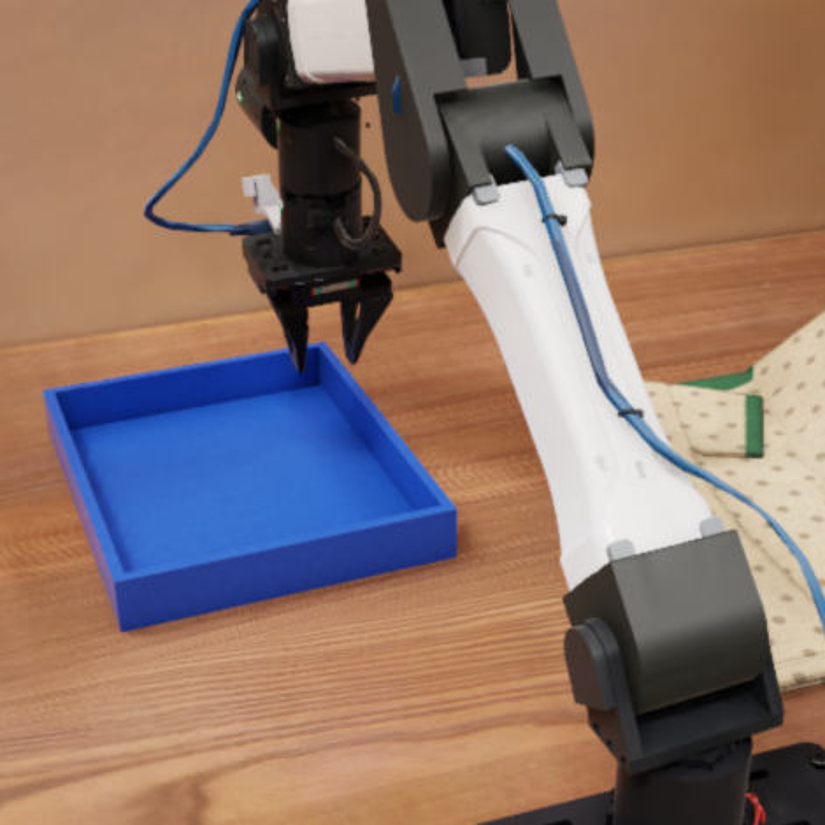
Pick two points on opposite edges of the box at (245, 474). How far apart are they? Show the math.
Real size ≈ 23.6 cm
Edges: (77, 512), (401, 439)
Size in the image = √((401 − 77)² + (512 − 439)²) = 332 px
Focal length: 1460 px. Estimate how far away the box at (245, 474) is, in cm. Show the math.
Depth = focal length × real size / size in the image = 1460 × 23.6 / 332 = 103.8 cm
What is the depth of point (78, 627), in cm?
93.3
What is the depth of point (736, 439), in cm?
111.1
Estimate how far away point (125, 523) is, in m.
1.029
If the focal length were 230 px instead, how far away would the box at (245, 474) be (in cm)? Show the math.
Depth = focal length × real size / size in the image = 230 × 23.6 / 332 = 16.3 cm
